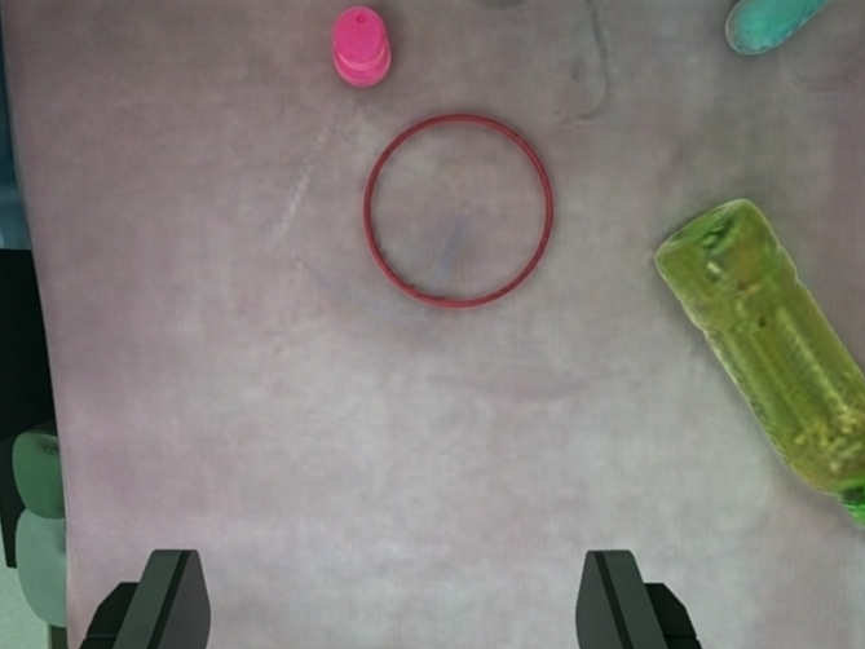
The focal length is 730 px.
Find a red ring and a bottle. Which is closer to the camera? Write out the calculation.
Red ring: at (420, 296), depth ≈ 44.9 cm
Bottle: at (732, 257), depth ≈ 39.3 cm
Depths: 39.3 < 44.9
Closer: bottle
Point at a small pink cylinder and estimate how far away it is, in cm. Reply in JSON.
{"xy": [352, 44], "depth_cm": 38.6}
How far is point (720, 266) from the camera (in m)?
0.40
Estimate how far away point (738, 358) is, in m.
0.42
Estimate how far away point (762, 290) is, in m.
0.40
